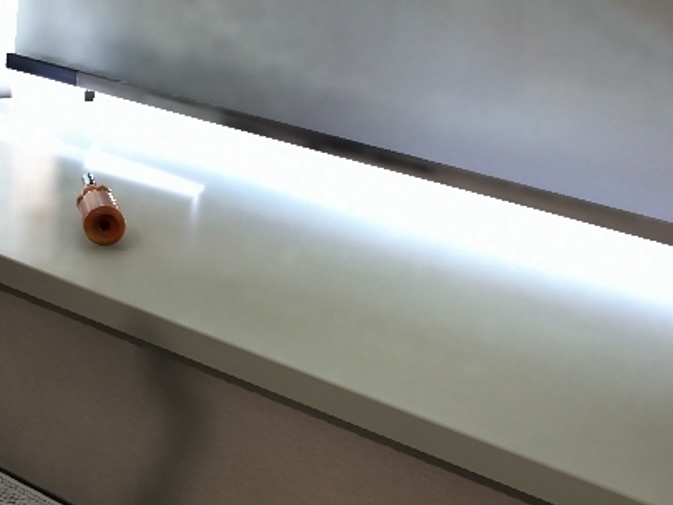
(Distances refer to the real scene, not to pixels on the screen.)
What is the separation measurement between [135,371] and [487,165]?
0.379 m

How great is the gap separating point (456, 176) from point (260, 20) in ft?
0.858

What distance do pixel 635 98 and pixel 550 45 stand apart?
8.7 centimetres

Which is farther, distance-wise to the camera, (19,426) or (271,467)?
(19,426)

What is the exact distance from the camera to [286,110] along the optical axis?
1382 millimetres

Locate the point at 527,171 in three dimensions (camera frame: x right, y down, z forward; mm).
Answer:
(155, -65, 1216)

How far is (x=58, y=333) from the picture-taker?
1.060 metres

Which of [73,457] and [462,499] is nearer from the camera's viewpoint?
[462,499]

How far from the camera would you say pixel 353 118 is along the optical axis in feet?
4.367

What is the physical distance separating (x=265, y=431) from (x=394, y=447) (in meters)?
0.104

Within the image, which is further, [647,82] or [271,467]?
[647,82]

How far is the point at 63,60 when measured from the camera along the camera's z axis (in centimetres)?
158.2

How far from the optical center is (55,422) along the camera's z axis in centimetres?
107.6

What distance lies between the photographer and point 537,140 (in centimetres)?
120.7

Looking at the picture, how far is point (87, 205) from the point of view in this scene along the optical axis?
3.685 feet

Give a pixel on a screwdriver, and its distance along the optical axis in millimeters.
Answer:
(97, 218), 1098 millimeters

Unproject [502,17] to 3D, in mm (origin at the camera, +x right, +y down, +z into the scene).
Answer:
(134, -190, 1215)

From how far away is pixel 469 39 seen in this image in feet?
4.064
